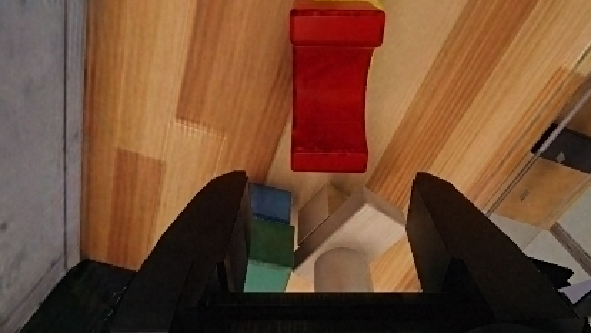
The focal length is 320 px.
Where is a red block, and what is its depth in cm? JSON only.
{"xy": [330, 103], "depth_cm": 12.8}
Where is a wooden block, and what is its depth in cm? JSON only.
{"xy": [324, 209], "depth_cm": 17.8}
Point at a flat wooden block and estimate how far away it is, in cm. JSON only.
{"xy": [364, 226], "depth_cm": 15.4}
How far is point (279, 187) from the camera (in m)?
0.200
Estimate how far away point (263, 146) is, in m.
0.186
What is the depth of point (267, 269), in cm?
15.0
